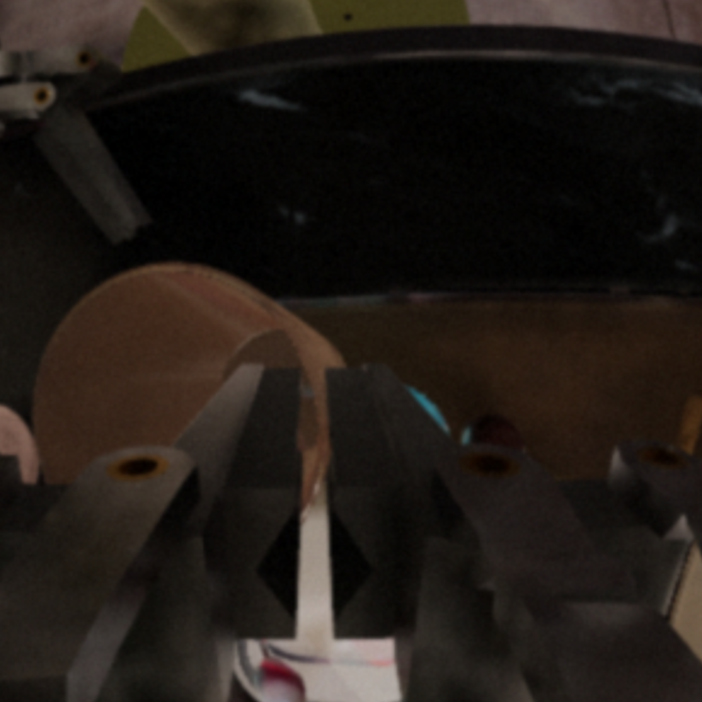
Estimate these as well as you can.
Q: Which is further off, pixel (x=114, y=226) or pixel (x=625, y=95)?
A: Pixel (x=625, y=95).
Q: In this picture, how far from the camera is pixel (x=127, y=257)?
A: 27.7 cm.
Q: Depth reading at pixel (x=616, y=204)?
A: 24.6 cm.
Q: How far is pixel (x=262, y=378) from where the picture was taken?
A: 10.1 cm.
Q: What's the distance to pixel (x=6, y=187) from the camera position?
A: 28.6 cm.
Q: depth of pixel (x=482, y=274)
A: 25.5 cm.
